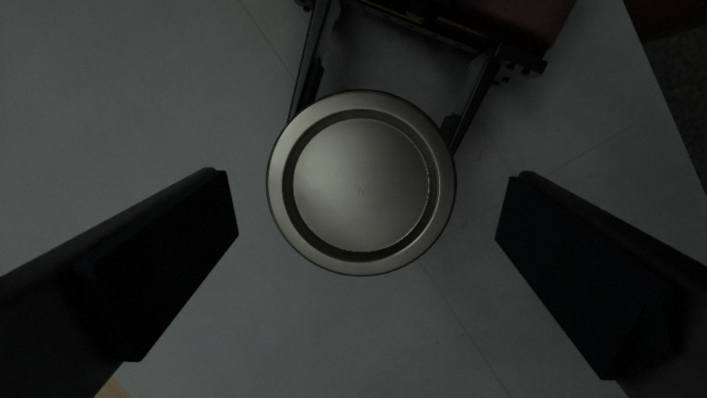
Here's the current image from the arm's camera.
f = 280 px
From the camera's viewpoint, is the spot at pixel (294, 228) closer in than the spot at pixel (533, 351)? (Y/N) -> Y.
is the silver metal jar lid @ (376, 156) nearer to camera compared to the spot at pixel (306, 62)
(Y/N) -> Y.
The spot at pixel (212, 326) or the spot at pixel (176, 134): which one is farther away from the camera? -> The spot at pixel (212, 326).
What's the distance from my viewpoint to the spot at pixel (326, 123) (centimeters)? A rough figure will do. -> Roughly 10 cm.
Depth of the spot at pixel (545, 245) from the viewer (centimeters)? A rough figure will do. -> Roughly 6 cm.
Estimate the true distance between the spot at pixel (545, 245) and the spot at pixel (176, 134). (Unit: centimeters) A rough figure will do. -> Roughly 23 cm.
